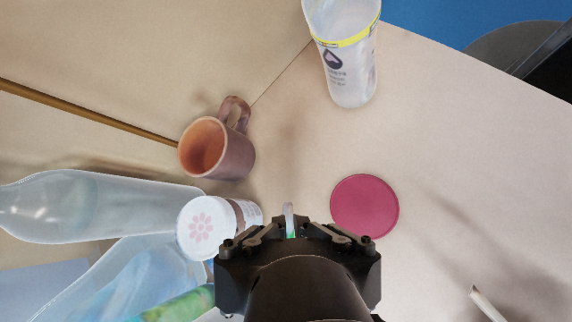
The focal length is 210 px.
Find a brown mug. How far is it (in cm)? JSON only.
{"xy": [220, 159], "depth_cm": 29.5}
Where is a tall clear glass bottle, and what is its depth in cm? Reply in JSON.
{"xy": [65, 196], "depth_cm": 21.0}
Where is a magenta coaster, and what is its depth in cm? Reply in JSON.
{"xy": [359, 202], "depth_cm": 29.7}
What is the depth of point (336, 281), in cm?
7.4
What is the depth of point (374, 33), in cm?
21.0
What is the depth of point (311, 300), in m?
0.061
